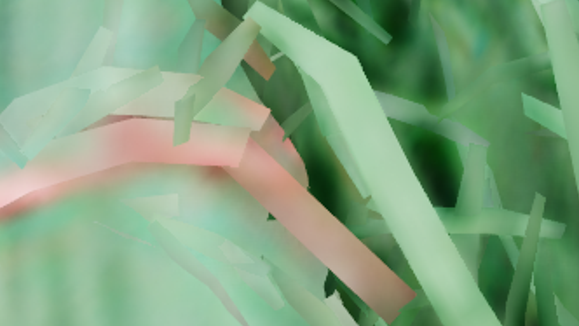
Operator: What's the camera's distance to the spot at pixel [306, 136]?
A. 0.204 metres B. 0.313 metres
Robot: A
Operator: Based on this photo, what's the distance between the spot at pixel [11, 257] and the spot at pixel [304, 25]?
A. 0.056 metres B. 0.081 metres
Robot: A
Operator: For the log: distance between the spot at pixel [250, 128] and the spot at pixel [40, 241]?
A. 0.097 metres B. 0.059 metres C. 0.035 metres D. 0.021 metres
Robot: C
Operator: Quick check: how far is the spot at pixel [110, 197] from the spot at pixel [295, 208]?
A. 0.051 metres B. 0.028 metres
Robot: B
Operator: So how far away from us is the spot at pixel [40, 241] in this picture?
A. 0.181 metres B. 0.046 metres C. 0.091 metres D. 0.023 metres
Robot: A
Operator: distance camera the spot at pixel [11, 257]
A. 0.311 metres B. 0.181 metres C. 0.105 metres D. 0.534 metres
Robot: B
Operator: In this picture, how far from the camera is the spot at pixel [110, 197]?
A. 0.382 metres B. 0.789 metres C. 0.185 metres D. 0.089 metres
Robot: C
